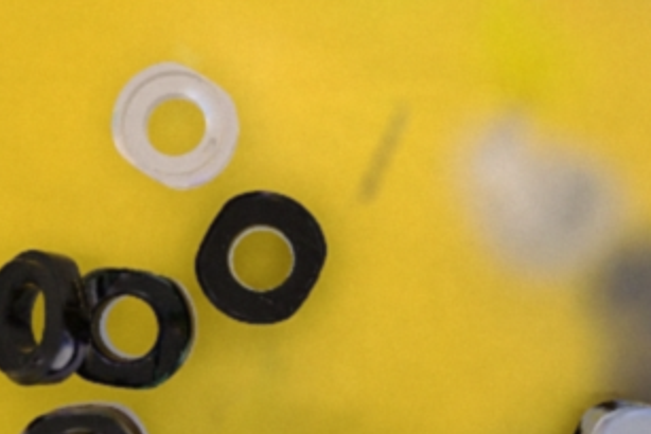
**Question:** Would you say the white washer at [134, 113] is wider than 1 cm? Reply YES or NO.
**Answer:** YES.

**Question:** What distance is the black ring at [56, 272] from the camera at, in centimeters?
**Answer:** 11.2 cm.

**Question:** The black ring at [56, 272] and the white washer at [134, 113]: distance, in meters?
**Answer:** 0.039 m.

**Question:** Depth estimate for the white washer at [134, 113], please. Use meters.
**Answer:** 0.125 m.

